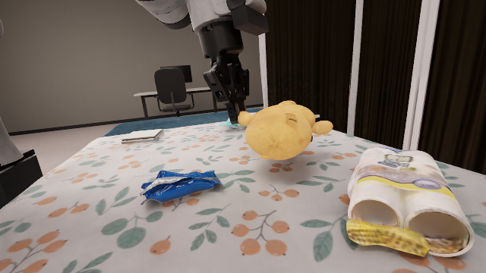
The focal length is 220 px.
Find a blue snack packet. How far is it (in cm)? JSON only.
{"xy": [167, 189], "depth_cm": 31.5}
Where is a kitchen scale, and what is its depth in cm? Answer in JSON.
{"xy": [143, 136], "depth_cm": 65.9}
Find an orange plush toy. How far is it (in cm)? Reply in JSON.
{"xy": [276, 140], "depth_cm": 29.5}
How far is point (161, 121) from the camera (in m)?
0.994
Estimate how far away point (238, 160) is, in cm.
46.3
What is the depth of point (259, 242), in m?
0.231
